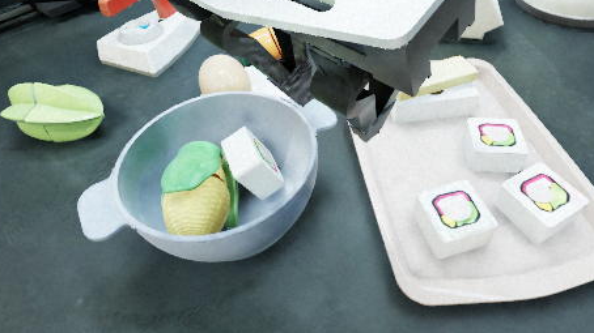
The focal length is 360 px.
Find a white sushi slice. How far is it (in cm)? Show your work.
Pixel: (453, 216)
Edges: (422, 233), (483, 202)
Apparent size = √((483 - 422)² + (233 - 202)²) = 68 px
True size ≈ 4.2 cm
Distance = focal length · true size / apparent size = 360 · 4.2 / 68 = 22.2 cm
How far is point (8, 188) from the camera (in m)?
0.28
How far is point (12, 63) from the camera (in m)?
0.40
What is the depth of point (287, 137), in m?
0.27
